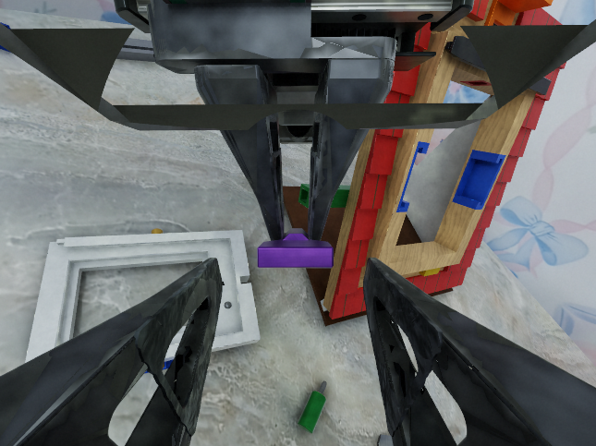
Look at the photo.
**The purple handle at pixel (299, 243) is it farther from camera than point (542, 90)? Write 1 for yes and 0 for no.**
0

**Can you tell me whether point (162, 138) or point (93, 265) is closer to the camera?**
point (93, 265)

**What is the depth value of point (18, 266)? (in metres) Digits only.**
0.213

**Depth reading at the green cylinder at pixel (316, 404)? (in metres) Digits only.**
0.229

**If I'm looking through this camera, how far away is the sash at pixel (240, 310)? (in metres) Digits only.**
0.232

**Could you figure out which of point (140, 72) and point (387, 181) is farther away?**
point (140, 72)

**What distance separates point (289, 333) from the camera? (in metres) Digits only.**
0.270

